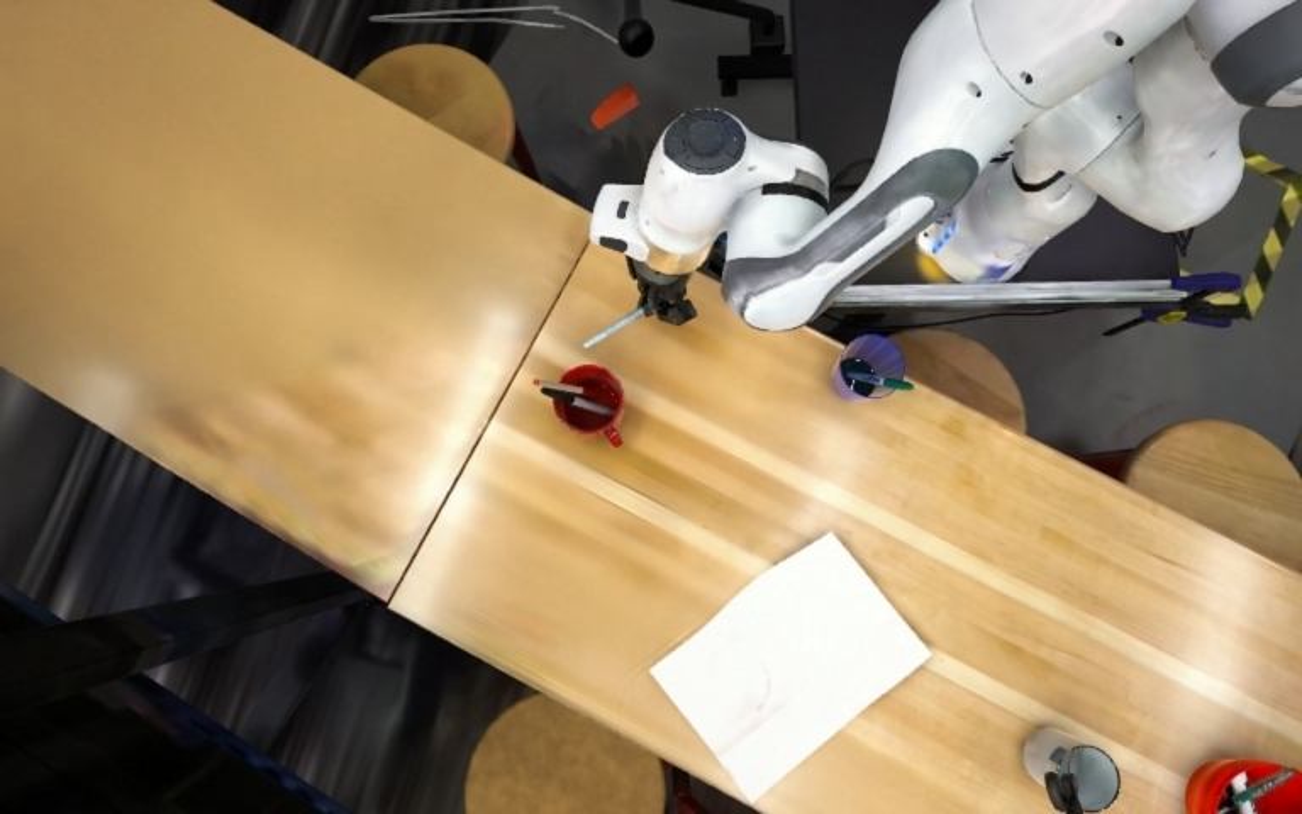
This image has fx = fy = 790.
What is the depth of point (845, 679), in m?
1.02
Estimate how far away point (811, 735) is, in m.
1.01
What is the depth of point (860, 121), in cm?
117.6
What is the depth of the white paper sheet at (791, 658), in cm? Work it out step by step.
True size ~ 29.5 cm
Edges: (700, 735), (877, 588)
Size in pixels = sqrt((877 - 700)**2 + (735 - 588)**2) = 230 px
Distance = focal length * true size / size in pixels = 790 * 29.5 / 230 = 101.3 cm
